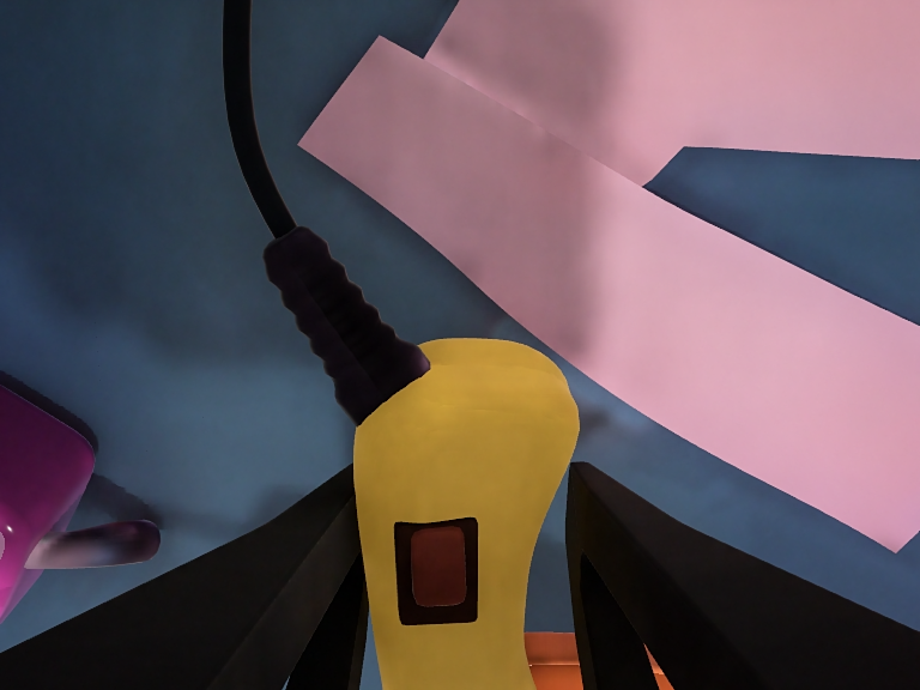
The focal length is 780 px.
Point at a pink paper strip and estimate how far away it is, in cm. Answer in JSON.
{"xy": [827, 430], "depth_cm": 15.8}
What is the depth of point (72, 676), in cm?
5.2
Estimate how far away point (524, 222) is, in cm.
14.5
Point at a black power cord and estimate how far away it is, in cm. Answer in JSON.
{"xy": [247, 150], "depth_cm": 9.0}
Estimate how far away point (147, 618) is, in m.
0.061
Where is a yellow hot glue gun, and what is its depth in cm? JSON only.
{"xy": [448, 488], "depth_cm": 9.3}
